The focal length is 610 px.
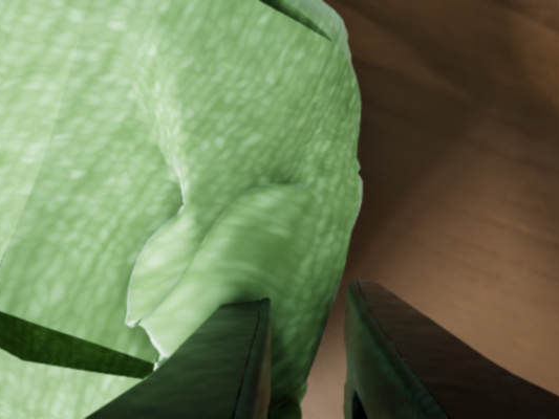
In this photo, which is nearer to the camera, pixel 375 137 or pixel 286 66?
pixel 286 66

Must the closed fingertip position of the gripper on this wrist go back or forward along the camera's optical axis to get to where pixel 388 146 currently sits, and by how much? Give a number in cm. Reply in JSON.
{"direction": "forward", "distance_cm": 6.5}

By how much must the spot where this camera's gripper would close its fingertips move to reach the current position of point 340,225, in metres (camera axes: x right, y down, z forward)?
(0.005, -0.013, 0.000)

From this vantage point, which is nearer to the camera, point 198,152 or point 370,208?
point 198,152

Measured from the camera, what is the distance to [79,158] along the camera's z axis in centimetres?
7.7

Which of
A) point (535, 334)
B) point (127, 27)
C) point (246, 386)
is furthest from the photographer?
point (535, 334)

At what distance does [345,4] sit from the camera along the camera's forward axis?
0.149 metres

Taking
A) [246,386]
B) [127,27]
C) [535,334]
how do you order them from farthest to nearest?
[535,334]
[127,27]
[246,386]

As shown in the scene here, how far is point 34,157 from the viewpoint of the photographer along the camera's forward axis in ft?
0.250

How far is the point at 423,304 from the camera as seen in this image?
148mm

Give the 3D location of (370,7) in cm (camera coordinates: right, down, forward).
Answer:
(2.2, -4.9, 14.7)

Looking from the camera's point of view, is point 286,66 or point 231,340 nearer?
point 231,340

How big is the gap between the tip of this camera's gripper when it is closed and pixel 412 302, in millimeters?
72

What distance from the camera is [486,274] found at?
0.144m

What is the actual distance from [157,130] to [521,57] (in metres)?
0.098

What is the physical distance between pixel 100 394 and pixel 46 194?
0.094 feet

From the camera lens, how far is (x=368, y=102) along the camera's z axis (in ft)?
0.488

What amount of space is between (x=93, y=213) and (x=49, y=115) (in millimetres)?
13

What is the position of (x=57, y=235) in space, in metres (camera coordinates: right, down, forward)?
(-0.028, 0.003, 0.077)

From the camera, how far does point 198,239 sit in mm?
74

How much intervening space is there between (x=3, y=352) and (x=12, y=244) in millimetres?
15

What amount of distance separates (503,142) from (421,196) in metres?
0.022

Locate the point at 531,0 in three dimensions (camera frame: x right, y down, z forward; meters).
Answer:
(0.057, -0.048, 0.139)

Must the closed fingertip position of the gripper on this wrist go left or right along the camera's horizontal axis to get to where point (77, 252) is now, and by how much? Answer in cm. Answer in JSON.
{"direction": "left", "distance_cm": 2.9}

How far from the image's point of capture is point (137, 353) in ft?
0.264

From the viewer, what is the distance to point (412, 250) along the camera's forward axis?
0.148 m
